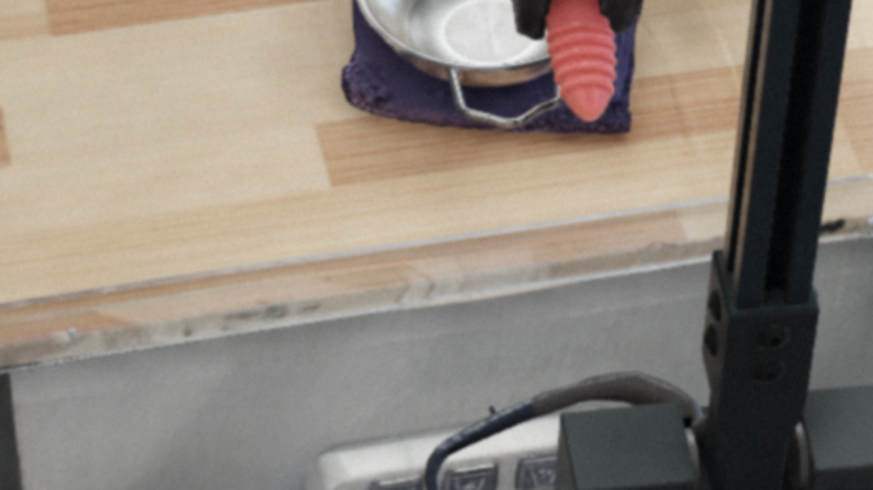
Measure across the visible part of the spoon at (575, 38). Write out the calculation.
Physical span ≈ 2.4 cm
Opposite edges: (546, 42), (613, 33)
Span in pixels = √((613 - 546)² + (42 - 33)²) = 68 px
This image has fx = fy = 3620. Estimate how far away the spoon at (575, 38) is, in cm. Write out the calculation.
Depth = focal length · physical span / span in pixels = 3620 · 2.4 / 68 = 127.8 cm
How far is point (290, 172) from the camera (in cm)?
127.8
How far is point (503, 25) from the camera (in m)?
1.32
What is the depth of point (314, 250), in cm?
125.4
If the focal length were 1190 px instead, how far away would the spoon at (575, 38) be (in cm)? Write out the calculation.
Depth = focal length · physical span / span in pixels = 1190 · 2.4 / 68 = 42.0 cm
